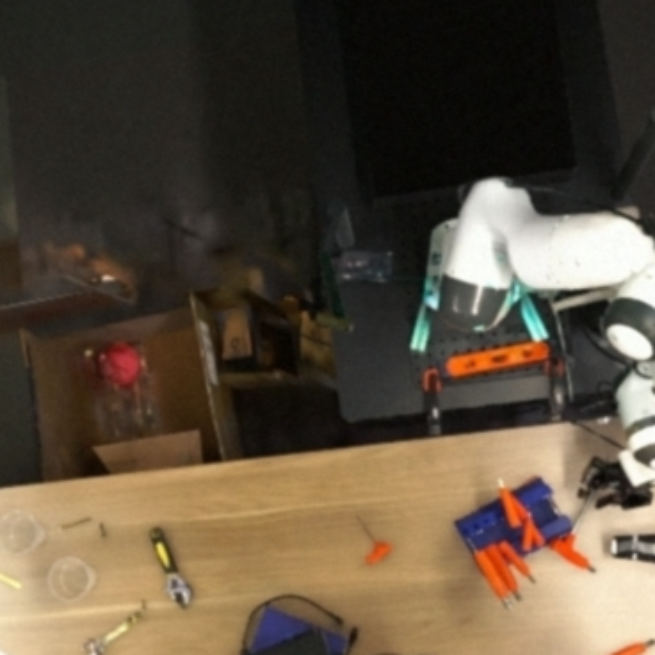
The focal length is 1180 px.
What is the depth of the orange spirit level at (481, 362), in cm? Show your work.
Real size: about 22.2 cm
Edge pixels: (439, 371), (558, 347)
Apparent size = sqrt((558 - 439)^2 + (371 - 347)^2) = 121 px
Distance from the camera = focal length * real size / apparent size = 1180 * 22.2 / 121 = 216.5 cm
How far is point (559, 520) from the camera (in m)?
2.246
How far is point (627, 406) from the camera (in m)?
2.009
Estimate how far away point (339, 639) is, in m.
2.313
